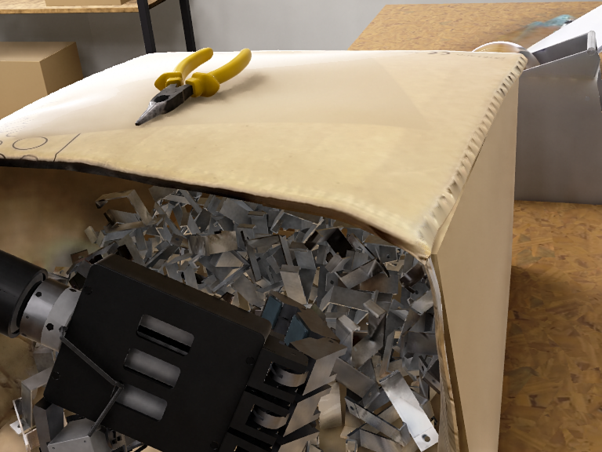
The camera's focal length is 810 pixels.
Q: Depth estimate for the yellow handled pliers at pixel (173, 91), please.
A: 643 mm
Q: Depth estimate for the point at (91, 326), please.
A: 525 mm
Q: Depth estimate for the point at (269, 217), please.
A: 939 mm
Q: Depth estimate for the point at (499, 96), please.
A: 715 mm
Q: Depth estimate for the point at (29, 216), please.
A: 838 mm
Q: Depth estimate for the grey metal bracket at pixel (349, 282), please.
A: 804 mm
